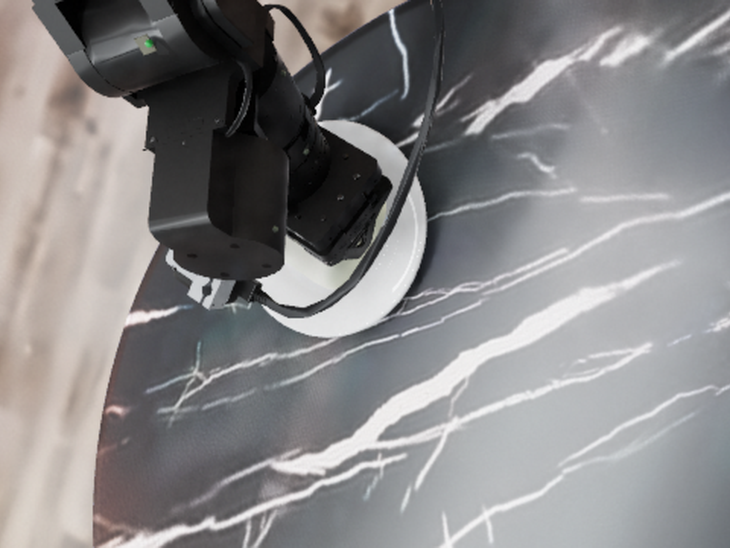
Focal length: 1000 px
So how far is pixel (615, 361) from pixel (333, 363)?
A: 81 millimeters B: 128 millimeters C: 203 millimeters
C
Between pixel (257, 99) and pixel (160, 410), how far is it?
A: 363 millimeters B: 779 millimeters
A
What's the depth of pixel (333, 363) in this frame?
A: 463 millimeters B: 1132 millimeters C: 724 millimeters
C
